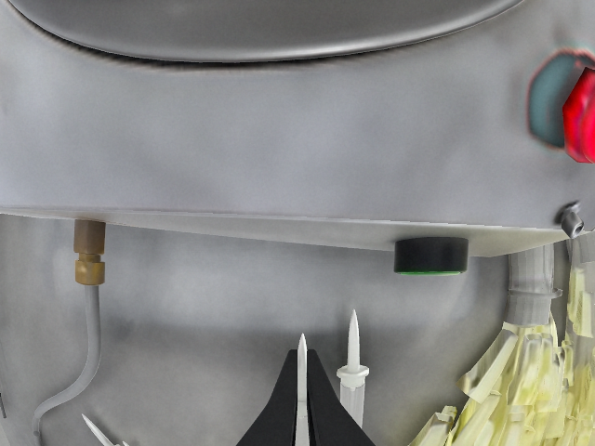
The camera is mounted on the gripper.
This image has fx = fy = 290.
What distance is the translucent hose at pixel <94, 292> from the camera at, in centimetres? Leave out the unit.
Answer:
8.9
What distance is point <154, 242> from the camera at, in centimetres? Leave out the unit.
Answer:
13.1
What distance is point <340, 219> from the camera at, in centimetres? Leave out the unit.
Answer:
6.3
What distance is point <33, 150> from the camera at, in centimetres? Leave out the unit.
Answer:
4.7
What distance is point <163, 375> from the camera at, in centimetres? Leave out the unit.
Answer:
12.7
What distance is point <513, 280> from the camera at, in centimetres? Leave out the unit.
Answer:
12.6
